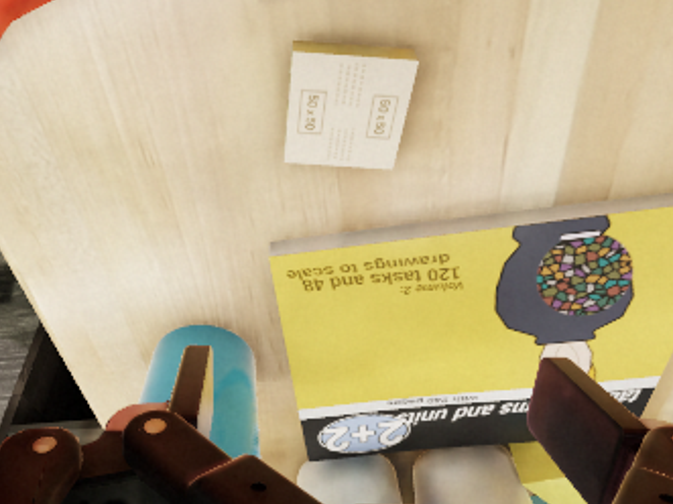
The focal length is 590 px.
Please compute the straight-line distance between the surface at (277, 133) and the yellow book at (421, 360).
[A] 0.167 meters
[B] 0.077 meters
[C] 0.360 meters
[A] 0.167 meters
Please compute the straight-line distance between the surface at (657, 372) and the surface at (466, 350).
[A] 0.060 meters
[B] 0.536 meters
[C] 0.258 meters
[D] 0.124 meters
[D] 0.124 meters
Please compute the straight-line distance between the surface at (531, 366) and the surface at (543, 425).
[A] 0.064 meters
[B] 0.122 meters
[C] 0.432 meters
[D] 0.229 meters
[D] 0.229 meters
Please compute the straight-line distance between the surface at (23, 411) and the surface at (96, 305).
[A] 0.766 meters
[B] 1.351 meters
[B] 1.351 meters
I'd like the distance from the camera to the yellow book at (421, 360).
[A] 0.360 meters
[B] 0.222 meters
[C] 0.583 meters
[A] 0.360 meters
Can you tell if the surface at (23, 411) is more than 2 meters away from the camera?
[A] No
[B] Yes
[A] No
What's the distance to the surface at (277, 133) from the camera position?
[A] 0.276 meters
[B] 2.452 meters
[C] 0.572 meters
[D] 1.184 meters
[A] 0.276 meters
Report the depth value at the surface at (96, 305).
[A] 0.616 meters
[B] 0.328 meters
[B] 0.328 meters
